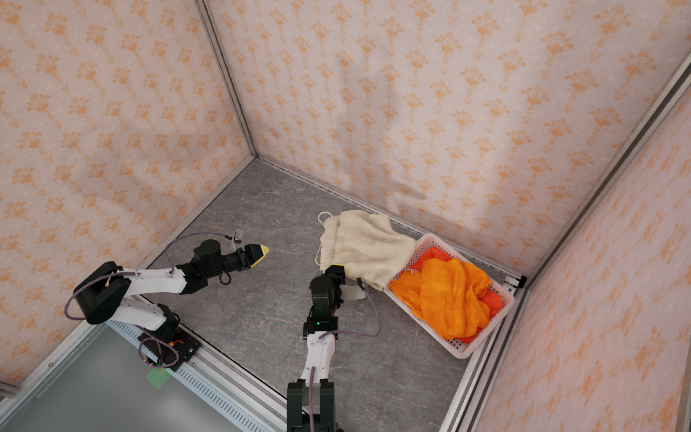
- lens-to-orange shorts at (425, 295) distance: 1.2 metres
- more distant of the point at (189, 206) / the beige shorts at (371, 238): the point at (189, 206)
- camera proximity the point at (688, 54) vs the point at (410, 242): the point at (688, 54)
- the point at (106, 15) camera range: 1.0 metres
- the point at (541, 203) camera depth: 1.1 metres
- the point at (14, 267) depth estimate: 1.1 metres
